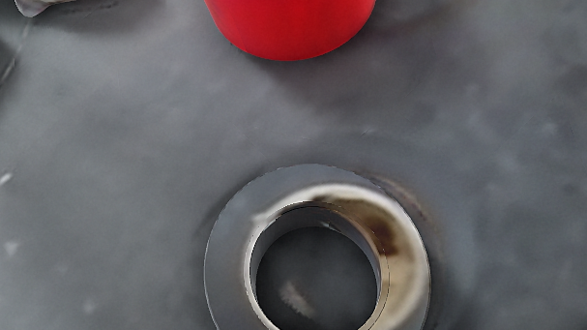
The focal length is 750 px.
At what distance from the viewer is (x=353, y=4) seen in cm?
21.6

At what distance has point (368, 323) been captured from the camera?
185 millimetres

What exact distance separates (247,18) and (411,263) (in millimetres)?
82

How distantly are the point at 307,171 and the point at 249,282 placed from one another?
0.033 metres

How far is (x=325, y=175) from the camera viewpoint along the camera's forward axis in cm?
20.1

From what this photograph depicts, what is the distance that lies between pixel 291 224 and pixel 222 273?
0.026 meters

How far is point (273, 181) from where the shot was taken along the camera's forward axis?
201 millimetres

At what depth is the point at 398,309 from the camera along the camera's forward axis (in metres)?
0.186

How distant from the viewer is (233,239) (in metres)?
0.197

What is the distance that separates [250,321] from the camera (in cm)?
18.9

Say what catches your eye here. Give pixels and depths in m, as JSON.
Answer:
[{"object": "grey tape roll", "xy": [238, 235], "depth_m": 0.197}]

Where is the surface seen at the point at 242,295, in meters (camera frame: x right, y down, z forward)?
(-0.013, 0.033, 0.191)

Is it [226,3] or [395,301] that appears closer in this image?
[395,301]

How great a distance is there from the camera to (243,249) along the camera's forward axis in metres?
0.196

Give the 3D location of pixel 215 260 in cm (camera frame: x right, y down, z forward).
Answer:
(-2.0, 2.5, 19.5)
